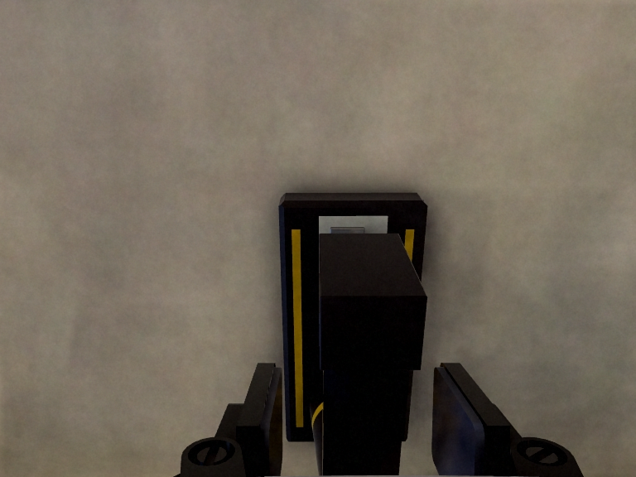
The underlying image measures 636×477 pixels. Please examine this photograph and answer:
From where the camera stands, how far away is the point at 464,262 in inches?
7.28

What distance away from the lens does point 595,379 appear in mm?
206

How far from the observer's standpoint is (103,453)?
0.722 ft

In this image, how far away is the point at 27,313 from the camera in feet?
0.633

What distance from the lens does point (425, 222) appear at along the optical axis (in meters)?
0.165

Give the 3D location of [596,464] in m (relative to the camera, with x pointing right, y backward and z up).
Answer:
(0.133, -0.223, -0.108)

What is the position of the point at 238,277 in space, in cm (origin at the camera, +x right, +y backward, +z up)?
(-3.2, -18.7, -1.6)

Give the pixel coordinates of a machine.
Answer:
(341, 377)

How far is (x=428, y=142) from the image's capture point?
6.61 inches

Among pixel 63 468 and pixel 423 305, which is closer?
pixel 423 305

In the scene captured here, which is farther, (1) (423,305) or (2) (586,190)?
(2) (586,190)

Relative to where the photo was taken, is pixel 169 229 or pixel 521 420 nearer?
pixel 169 229

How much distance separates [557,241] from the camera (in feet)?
0.596

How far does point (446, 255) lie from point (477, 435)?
3.53 inches

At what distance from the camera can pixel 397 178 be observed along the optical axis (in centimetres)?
17.3

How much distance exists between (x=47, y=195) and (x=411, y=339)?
14.5cm

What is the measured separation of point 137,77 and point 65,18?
2.8cm

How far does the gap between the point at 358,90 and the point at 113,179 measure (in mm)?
95
